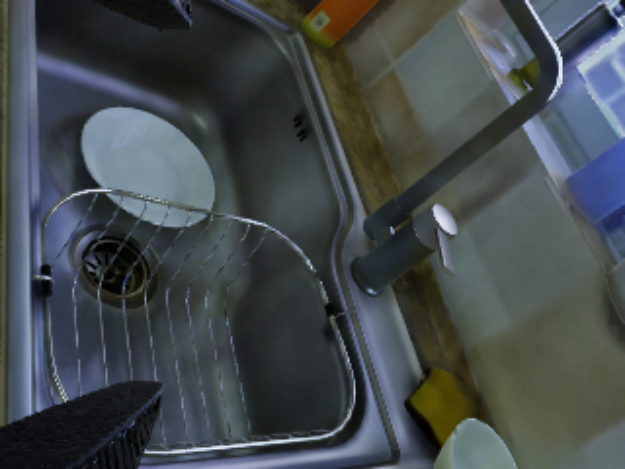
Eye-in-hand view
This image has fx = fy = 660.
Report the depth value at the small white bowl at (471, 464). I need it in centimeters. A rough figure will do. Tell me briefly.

71 centimetres.

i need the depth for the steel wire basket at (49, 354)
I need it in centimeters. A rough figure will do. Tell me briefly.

Depth: 51 centimetres.

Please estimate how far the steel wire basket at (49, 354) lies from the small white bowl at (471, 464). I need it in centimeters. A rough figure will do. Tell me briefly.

Around 43 centimetres, point to point.

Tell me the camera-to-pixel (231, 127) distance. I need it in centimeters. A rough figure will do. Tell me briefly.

Roughly 105 centimetres.

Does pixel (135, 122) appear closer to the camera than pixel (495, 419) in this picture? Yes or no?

No.

